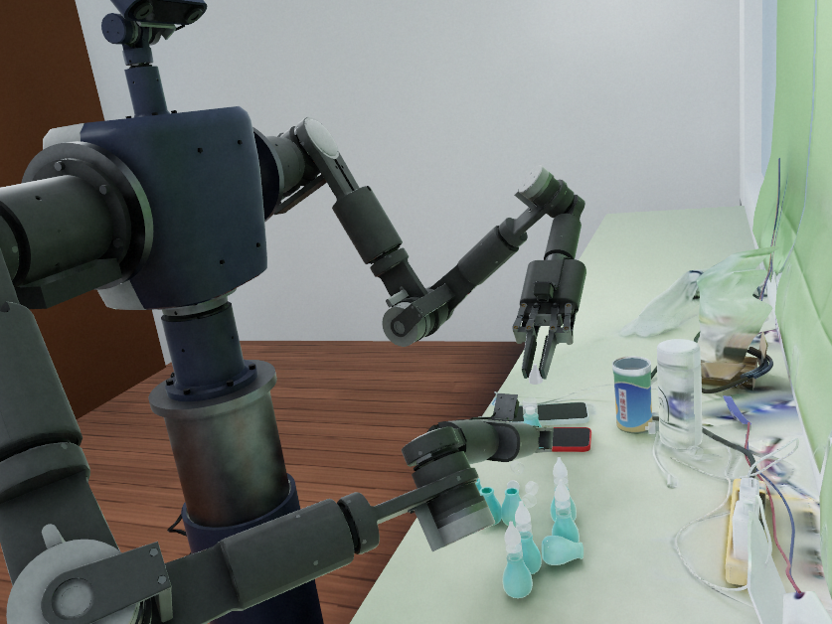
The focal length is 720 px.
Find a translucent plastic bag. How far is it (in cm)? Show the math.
Location: (728, 279)
Opposite edges: (699, 300), (772, 306)
Apparent span = sqrt((772 - 699)**2 + (306 - 300)**2) = 73 px
Actual span ~ 13.2 cm
Distance = focal length * actual span / apparent span = 720 * 13.2 / 73 = 130.2 cm
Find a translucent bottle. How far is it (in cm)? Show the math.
Location: (675, 421)
Opposite edges: (659, 406), (701, 405)
Apparent span = sqrt((701 - 659)**2 + (406 - 405)**2) = 42 px
Actual span ~ 6.6 cm
Distance = focal length * actual span / apparent span = 720 * 6.6 / 42 = 113.1 cm
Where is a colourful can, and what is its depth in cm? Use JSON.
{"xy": [631, 391], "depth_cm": 123.3}
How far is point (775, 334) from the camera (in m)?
1.603
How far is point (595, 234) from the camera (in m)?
2.779
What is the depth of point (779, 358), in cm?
148.0
